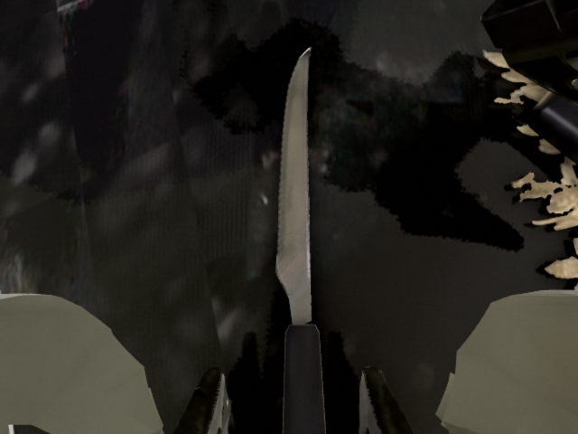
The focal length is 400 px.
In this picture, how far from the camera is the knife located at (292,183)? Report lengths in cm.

Approximately 16.5 centimetres.

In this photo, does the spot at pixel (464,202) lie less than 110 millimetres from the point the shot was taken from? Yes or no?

no

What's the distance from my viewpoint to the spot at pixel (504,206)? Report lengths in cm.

16.6 centimetres.

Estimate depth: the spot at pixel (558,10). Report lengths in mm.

That's 89 millimetres.

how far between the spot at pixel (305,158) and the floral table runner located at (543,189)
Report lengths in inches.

That's roughly 3.9 inches.

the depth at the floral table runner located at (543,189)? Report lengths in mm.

164 millimetres.

